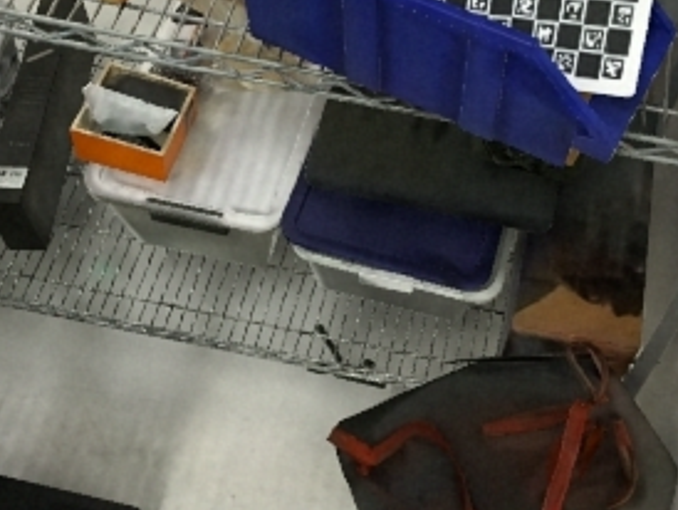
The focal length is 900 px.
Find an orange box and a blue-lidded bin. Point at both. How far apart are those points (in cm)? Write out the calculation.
Orange box: pixel (107, 149), depth ≈ 122.2 cm
Blue-lidded bin: pixel (402, 258), depth ≈ 120.7 cm
Offset in the image plane ≈ 42.9 cm
Depth offset = 122.2 - 120.7 = 1.5 cm
Straight-line distance = √(offset in the image plane² + depth offset²) = √(42.9² + 1.5²) = 42.9 cm
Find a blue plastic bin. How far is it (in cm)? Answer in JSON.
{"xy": [503, 90], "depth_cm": 72.3}
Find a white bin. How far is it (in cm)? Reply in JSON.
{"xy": [258, 154], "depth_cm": 129.2}
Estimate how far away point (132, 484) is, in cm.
137.3
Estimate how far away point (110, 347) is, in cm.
147.7
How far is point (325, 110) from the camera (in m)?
1.288
